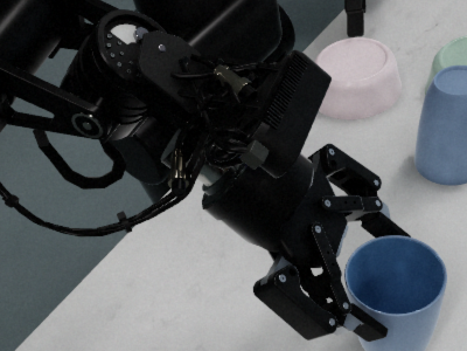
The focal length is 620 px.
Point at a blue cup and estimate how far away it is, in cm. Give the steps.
Position in the image: (440, 131)
Endpoints: (448, 185), (461, 65)
Size in pixels = √((461 - 448)² + (185 - 65)²) = 121 px
Actual size ≈ 12.3 cm
Distance = focal length · actual size / size in pixels = 620 · 12.3 / 121 = 63.0 cm
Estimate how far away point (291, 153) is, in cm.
35.5
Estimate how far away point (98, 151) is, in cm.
201.4
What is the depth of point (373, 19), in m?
0.885
